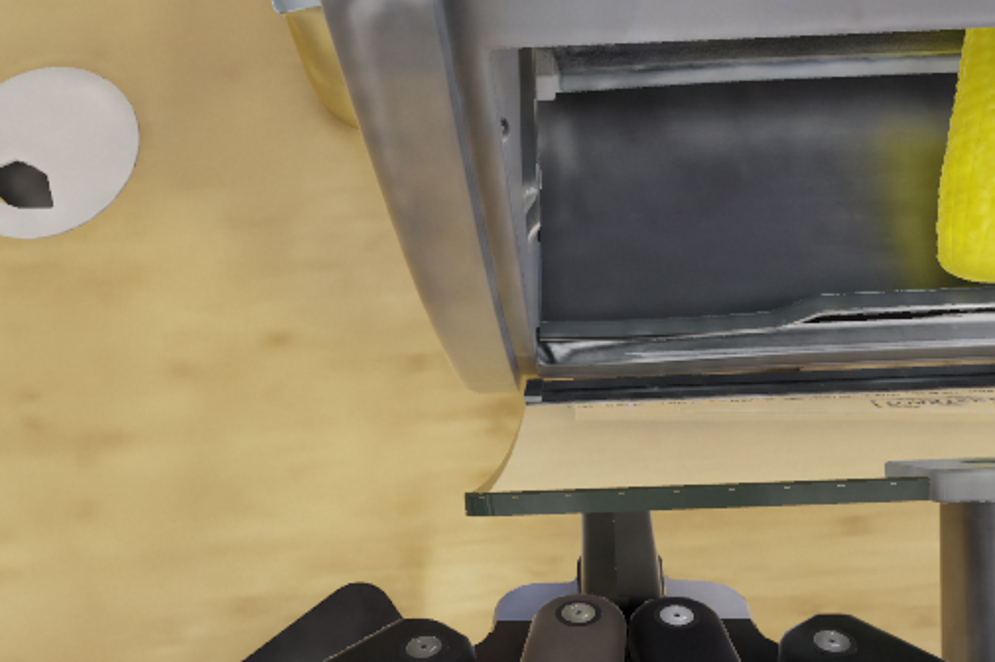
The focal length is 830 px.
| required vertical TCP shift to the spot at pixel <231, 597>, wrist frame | 118 millimeters down. |
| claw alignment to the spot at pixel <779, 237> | 69 millimeters right, then 30 millimeters up. |
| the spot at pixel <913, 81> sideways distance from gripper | 126 millimeters right. |
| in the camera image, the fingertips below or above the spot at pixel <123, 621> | Above. |
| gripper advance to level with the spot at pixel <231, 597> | 171 millimeters. |
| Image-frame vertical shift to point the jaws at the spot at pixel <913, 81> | Up. |
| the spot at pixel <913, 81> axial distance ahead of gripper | 219 millimeters. |
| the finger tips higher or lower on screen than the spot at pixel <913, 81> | Lower. |
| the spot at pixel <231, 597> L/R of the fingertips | Left. |
